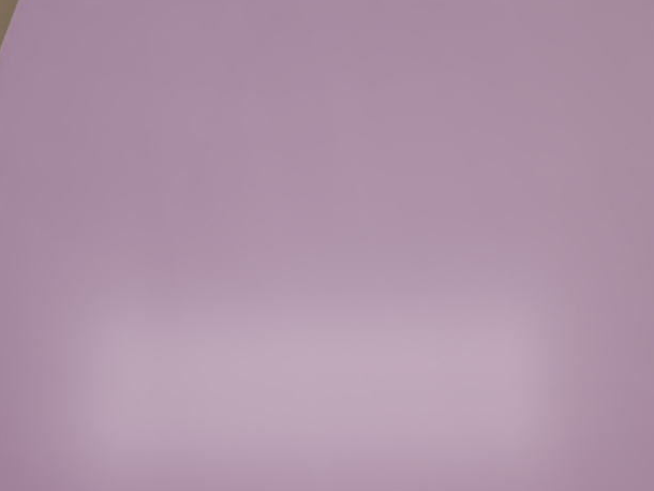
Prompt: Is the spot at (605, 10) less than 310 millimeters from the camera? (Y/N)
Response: Y

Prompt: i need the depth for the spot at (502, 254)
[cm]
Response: approx. 11.2 centimeters

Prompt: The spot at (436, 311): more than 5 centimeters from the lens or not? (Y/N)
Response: Y

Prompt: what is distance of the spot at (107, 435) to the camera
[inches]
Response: approx. 3.9 inches

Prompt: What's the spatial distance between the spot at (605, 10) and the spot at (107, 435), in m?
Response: approx. 0.082 meters

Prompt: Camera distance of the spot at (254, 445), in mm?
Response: approx. 98 millimeters

